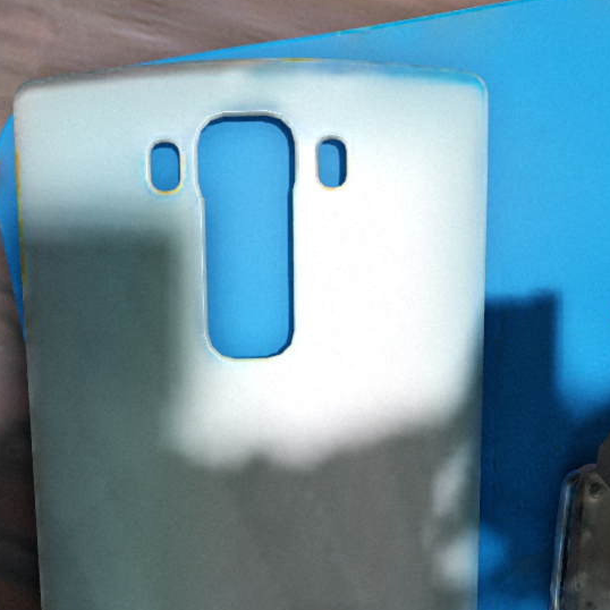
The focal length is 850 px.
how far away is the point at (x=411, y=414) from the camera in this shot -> Approximately 13.0 cm
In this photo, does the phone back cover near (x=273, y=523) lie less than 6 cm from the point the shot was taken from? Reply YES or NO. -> NO
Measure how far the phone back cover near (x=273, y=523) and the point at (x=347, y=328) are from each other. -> Approximately 3.2 cm
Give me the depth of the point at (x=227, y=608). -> Approximately 12.8 cm
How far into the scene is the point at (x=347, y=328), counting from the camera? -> Approximately 12.7 cm
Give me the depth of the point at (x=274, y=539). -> Approximately 12.8 cm
